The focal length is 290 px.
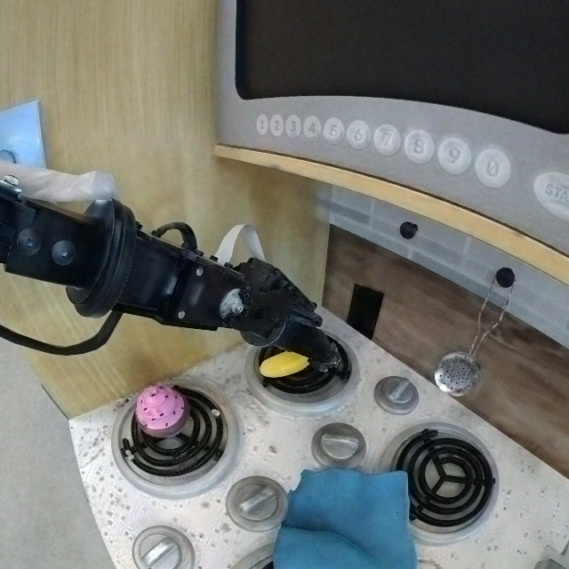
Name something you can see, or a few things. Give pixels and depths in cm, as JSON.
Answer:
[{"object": "pink cupcake", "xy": [156, 412], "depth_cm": 20.9}, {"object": "hanging metal strainer spoon", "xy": [441, 379], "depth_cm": 27.5}, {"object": "stove knob", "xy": [331, 444], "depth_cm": 24.0}]

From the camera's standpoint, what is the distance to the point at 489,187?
0.277 ft

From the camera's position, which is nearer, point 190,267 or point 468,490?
point 190,267

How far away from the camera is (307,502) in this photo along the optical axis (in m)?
0.201

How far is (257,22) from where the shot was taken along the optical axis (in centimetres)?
14.7

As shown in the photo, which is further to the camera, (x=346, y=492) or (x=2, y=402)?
(x=2, y=402)

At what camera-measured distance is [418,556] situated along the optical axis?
0.149 metres

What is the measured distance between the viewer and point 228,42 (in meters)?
0.169

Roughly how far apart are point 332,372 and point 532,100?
0.976 feet

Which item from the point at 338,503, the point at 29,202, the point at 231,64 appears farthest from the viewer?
the point at 338,503

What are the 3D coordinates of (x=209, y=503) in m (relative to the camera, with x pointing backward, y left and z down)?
(-0.198, 0.065, 0.189)

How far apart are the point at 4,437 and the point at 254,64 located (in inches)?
54.55

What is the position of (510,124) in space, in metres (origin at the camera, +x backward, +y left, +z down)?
(-0.068, -0.077, -0.055)

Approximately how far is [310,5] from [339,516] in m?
0.357

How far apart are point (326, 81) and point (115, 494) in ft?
1.167

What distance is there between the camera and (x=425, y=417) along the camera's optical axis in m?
0.273

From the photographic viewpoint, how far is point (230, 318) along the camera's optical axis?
0.153 metres

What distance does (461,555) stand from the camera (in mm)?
140
